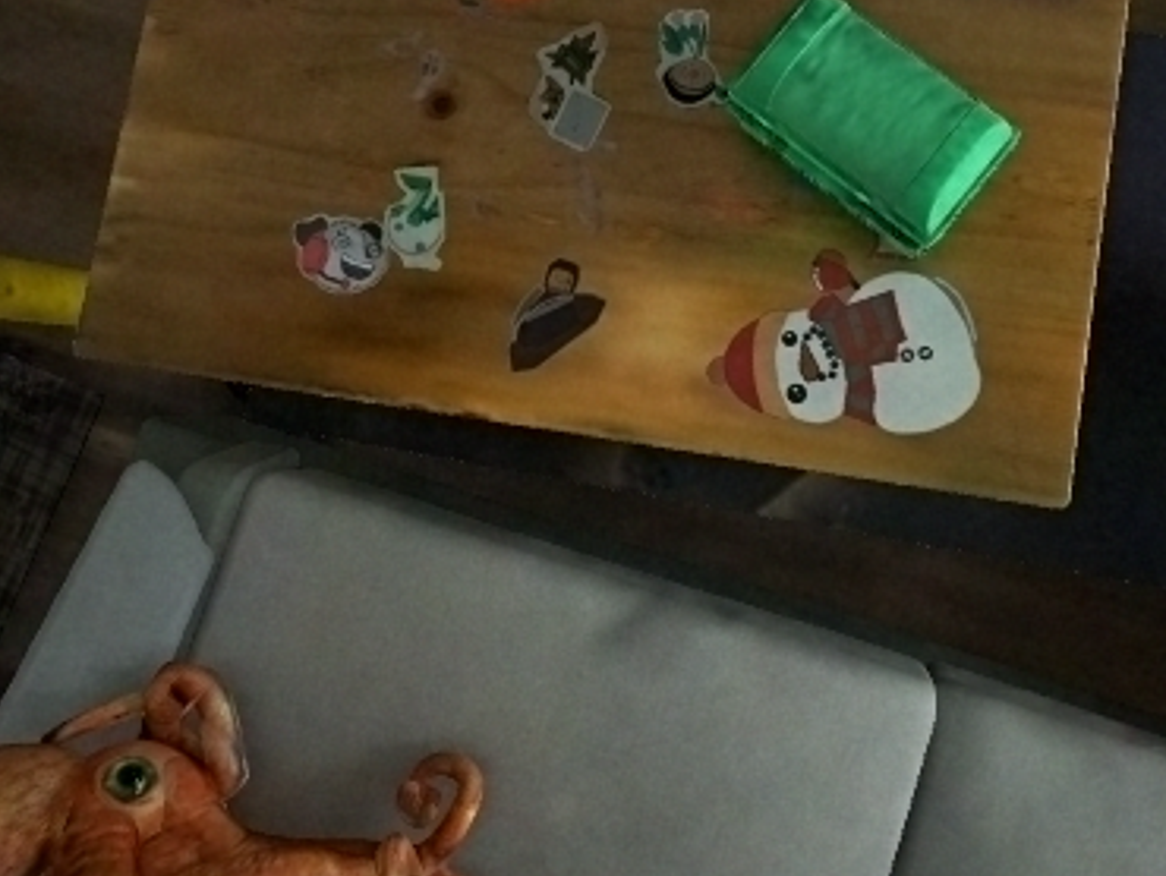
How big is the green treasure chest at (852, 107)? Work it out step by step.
Actual size ≈ 13.0 cm
Endpoints: (766, 41), (970, 198)
Apparent size = √((970 - 766)² + (198 - 41)²) = 257 px
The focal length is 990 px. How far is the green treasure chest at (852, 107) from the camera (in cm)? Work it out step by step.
Depth = focal length × actual size / apparent size = 990 × 13.0 / 257 = 50.1 cm
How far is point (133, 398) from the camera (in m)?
1.591
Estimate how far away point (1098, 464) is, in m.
1.060
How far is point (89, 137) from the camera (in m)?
1.647
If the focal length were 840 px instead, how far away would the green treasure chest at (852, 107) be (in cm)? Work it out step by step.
Depth = focal length × actual size / apparent size = 840 × 13.0 / 257 = 42.5 cm
